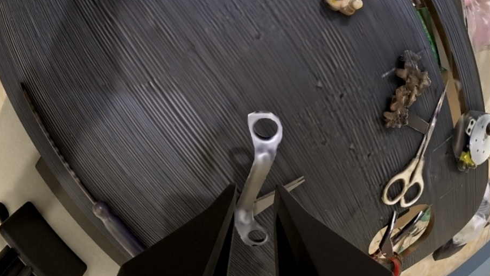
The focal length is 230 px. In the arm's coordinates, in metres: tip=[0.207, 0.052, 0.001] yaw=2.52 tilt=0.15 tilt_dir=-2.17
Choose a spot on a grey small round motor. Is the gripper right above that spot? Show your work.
Grey small round motor: pixel (484, 127)
Spot straight below the gripper: (255, 160)
Gap right in the picture ≈ 0.188 m
Gap up in the picture ≈ 0.046 m
Picture right, in the arm's axes = (cos(yaw), sin(yaw)) = (cos(2.52), sin(2.52)) = (-0.813, 0.582)
Picture up, in the arm's axes = (-sin(yaw), cos(yaw)) = (-0.582, -0.813)
Move = gap right × picture right + gap up × picture up = 0.188 × (-0.813, 0.582) + 0.046 × (-0.582, -0.813) = (-0.180, 0.072) m
Target = tip + move = (0.207, 0.052) + (-0.180, 0.072) = (0.027, 0.124) m
Length of the move = √((-0.180)² + 0.072²) = 0.194 m
Lined up (within 0.02 m)? 0.194 ≥ 0.02, so no
